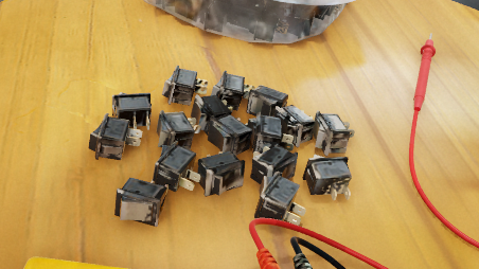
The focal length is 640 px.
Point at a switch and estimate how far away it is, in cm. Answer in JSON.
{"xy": [136, 111], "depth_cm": 34.6}
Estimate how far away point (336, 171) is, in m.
0.319
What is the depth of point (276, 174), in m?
0.309
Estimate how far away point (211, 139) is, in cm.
34.4
